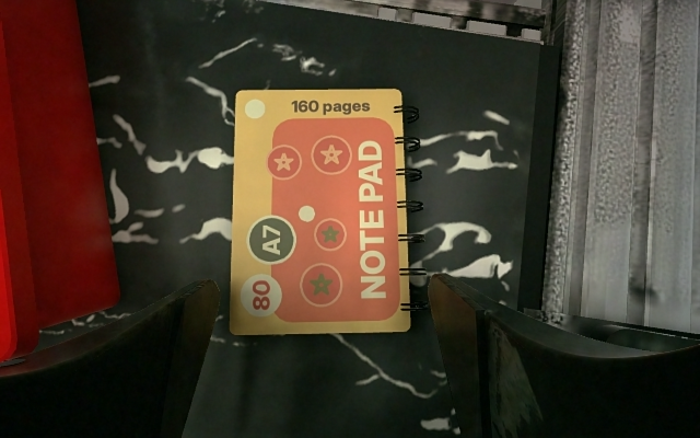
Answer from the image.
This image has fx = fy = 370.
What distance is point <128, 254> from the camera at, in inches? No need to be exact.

7 inches

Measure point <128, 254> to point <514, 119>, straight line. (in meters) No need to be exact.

0.19 meters

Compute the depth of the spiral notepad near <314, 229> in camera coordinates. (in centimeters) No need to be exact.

16 centimeters

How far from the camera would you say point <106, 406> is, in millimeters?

85 millimeters

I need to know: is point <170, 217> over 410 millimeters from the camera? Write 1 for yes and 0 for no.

0

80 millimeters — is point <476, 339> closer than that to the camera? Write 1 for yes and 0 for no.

0

